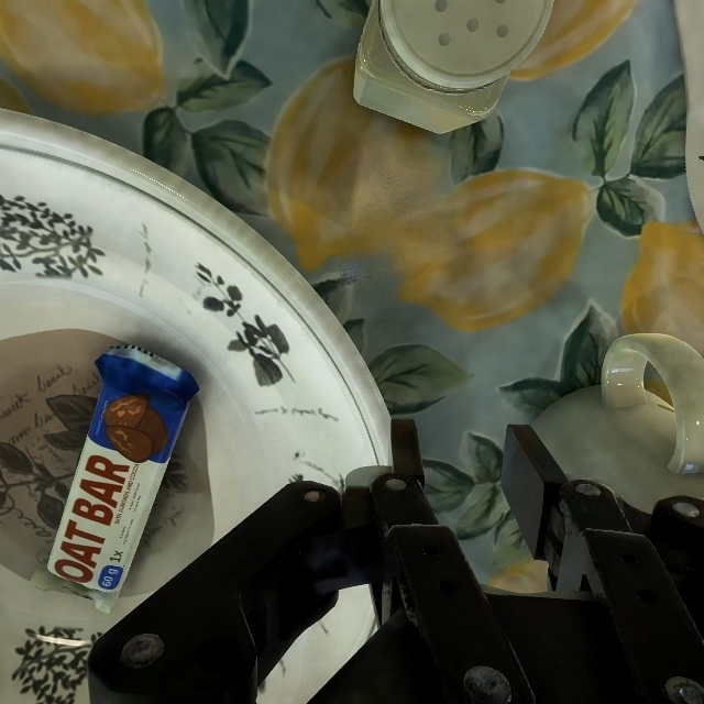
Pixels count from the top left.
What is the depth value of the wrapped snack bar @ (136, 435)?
24.7 cm

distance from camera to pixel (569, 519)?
11.4 cm

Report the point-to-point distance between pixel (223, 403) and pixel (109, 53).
15.4 cm

